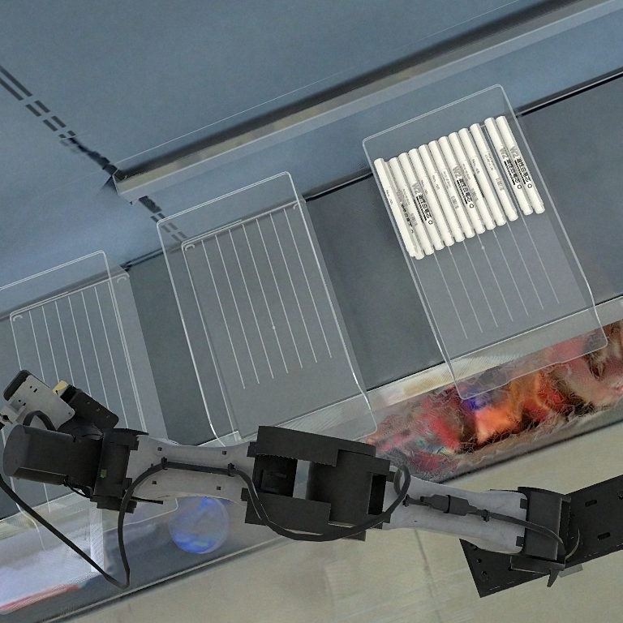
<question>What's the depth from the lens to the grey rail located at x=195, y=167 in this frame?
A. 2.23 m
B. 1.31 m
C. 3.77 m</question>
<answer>B.</answer>
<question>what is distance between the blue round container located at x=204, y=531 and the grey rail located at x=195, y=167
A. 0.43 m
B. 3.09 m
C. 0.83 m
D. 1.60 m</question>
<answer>C.</answer>
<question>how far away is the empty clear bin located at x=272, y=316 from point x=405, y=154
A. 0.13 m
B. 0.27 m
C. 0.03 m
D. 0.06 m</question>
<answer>B.</answer>
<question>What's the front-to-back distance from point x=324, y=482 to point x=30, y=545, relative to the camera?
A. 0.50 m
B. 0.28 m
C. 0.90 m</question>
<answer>C.</answer>
